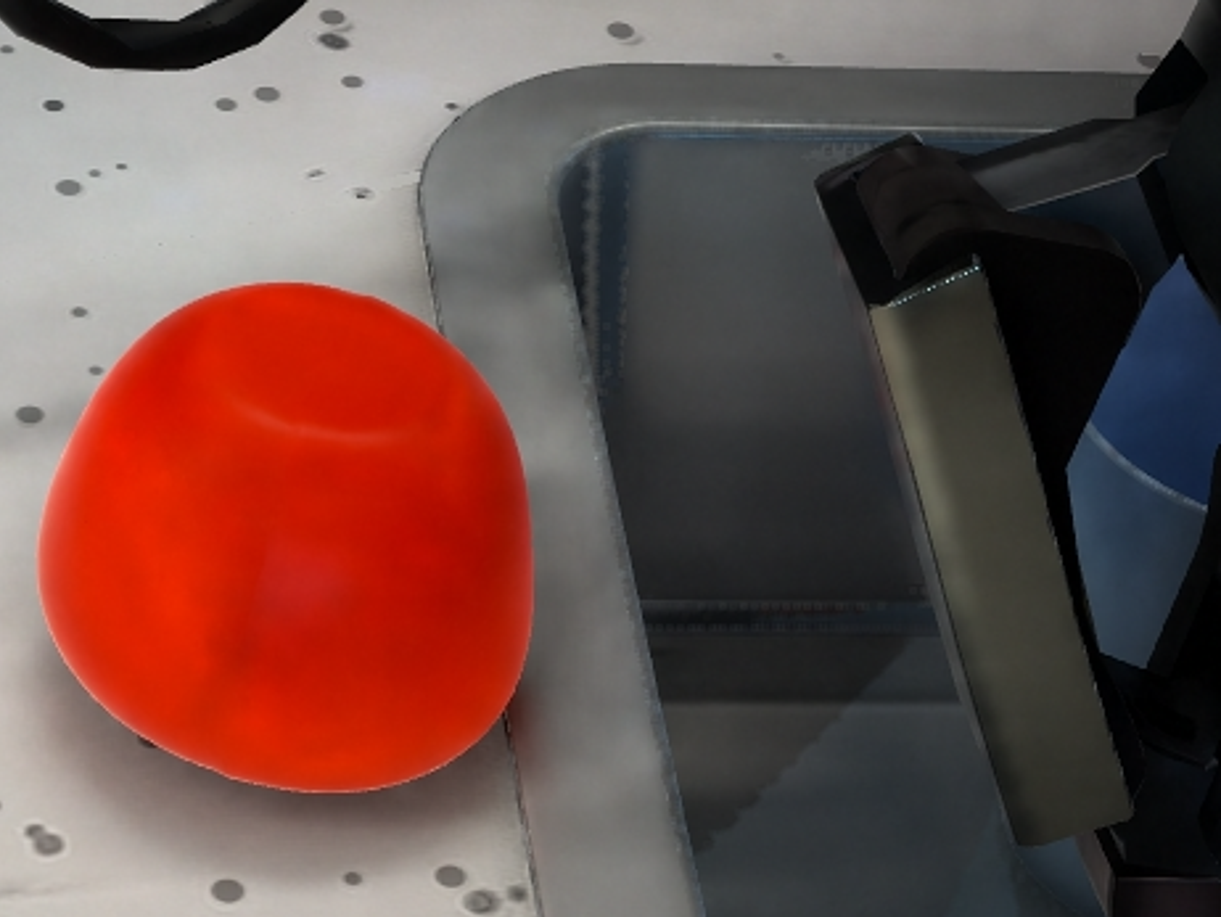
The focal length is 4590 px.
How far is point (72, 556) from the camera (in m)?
0.417
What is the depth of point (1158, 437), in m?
0.517
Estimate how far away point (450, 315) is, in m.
0.482
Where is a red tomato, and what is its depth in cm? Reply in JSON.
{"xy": [302, 466], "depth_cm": 40.6}
